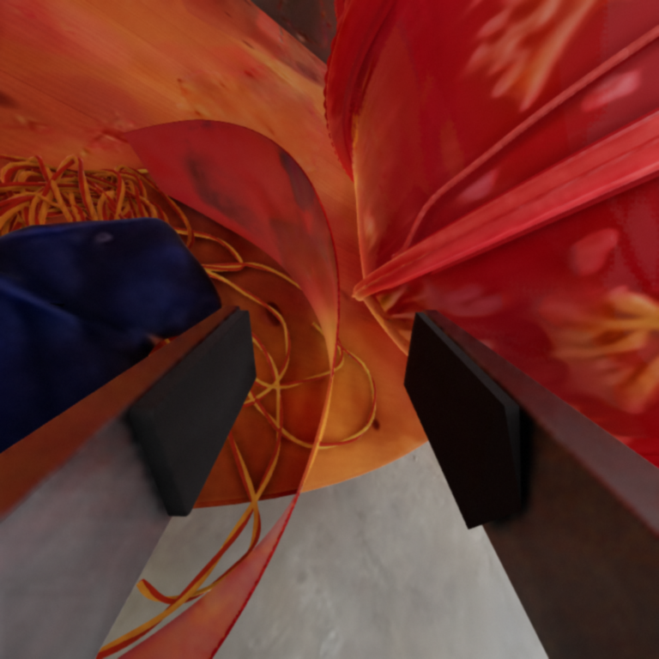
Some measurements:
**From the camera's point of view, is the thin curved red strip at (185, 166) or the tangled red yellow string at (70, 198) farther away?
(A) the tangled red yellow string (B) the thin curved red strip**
(B)

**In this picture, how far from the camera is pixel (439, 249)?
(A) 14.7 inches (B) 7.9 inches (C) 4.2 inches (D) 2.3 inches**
(C)

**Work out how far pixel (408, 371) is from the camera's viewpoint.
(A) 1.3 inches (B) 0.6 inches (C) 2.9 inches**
(C)

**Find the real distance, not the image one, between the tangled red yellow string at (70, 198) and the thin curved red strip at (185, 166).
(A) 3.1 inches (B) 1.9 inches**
(A)

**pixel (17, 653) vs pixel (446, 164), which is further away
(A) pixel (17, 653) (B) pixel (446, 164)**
(B)

